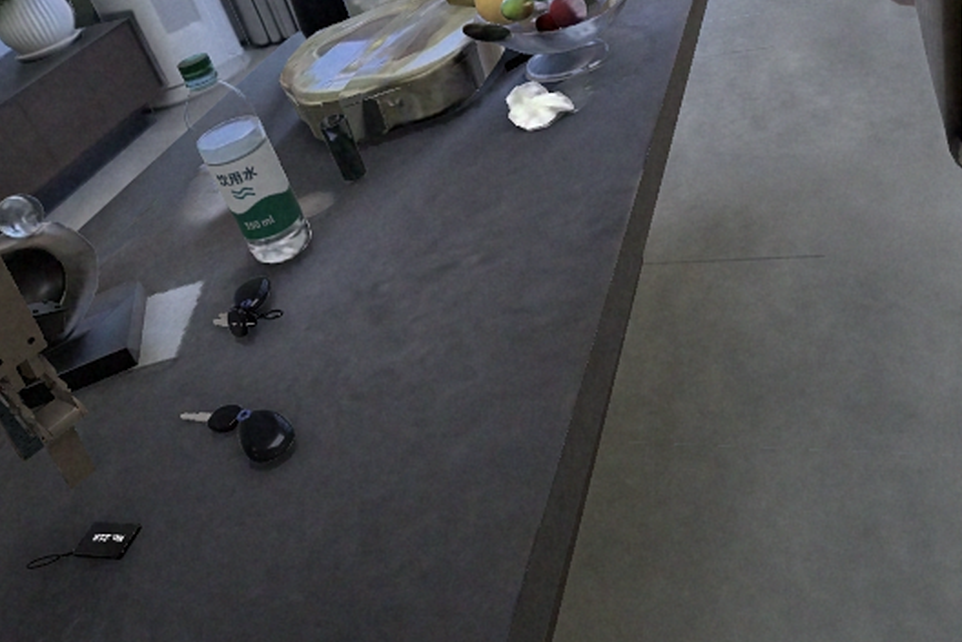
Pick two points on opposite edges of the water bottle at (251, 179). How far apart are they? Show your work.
True size ≈ 20.5 cm
Edges: (201, 78), (290, 258)
Apparent size = √((290 − 201)² + (258 − 78)²) = 201 px
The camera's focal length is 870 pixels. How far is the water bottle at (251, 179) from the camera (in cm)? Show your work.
Depth = focal length × true size ÷ apparent size = 870 × 20.5 ÷ 201 = 88.7 cm
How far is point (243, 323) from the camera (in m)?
0.80
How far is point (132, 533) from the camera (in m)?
0.64
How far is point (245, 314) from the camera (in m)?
0.81
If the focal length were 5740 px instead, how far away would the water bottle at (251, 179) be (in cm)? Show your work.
Depth = focal length × true size ÷ apparent size = 5740 × 20.5 ÷ 201 = 585.4 cm
